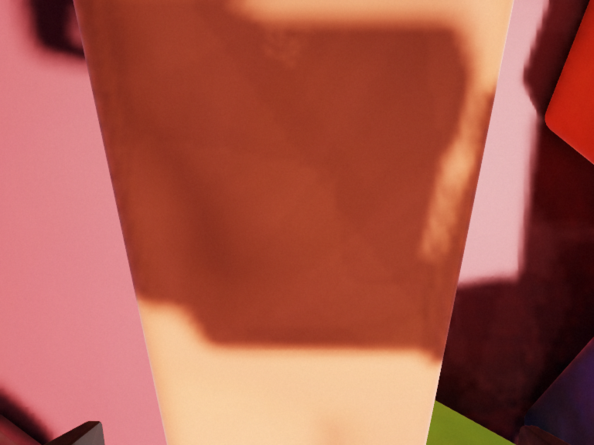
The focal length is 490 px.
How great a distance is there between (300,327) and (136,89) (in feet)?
0.20

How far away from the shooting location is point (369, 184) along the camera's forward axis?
95 millimetres

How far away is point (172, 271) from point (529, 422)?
1.011 feet

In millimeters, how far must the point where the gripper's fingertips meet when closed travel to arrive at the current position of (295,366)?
19

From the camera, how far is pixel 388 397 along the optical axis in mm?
125

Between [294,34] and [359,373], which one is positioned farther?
[359,373]

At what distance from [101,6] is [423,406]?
4.52 inches

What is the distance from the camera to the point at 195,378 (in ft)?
0.40

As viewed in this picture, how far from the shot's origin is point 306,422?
130mm

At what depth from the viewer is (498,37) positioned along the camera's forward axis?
0.08 metres

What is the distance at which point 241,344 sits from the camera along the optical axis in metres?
0.12

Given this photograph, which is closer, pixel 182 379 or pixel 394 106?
pixel 394 106

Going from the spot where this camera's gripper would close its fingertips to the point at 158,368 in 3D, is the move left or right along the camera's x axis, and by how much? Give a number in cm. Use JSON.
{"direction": "left", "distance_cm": 3.7}

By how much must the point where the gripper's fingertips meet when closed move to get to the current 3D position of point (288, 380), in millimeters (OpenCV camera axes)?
(-5, -10, 15)

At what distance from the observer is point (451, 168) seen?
0.09 meters

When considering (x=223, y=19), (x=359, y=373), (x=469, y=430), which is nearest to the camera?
(x=223, y=19)

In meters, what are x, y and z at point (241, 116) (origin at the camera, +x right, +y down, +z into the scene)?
(-0.010, -0.019, 0.089)

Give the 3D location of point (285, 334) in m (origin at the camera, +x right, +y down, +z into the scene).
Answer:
(-0.003, 0.026, 0.115)

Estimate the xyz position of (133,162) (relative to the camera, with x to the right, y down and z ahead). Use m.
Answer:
(-0.031, -0.011, 0.094)

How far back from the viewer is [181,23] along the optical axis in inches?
3.20

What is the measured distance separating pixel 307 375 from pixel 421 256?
4.3 cm

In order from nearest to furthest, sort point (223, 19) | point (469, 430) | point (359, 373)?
point (223, 19), point (359, 373), point (469, 430)

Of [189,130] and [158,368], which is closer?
[189,130]

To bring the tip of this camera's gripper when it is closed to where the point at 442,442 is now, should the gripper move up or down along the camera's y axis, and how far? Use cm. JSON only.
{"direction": "down", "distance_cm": 6.2}

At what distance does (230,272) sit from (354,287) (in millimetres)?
27

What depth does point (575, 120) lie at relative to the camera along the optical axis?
0.21 meters
